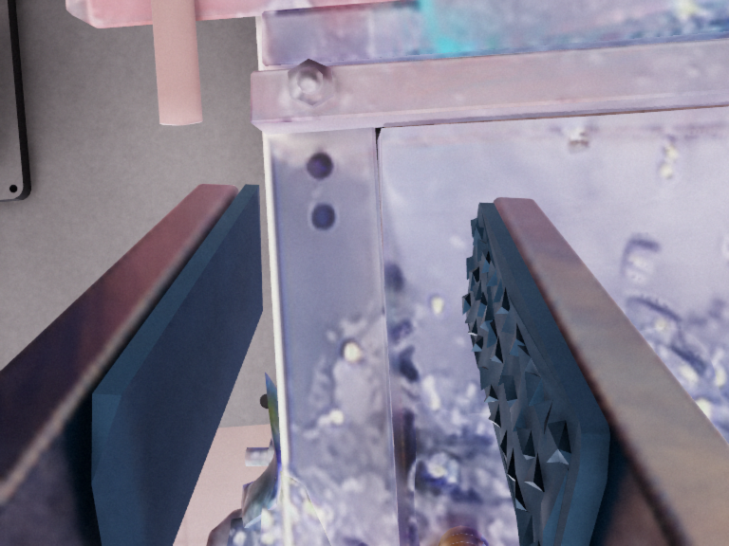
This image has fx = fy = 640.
### The spot at pixel (158,336) or the spot at pixel (320,108): which one is nearer the camera? Answer in JSON.
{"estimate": "spot at pixel (158,336)"}

### What's the distance from my viewpoint to the spot at pixel (693,143), in millimetres? Answer in JSON.
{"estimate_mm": 220}

### The spot at pixel (341,482) is how far from the camera, in millimetres? Answer in JSON.
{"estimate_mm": 226}

### How long would a straight line from the spot at pixel (282,500) to the spot at pixel (158,336) be, in millimetres? Answer in JSON.
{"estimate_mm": 193}

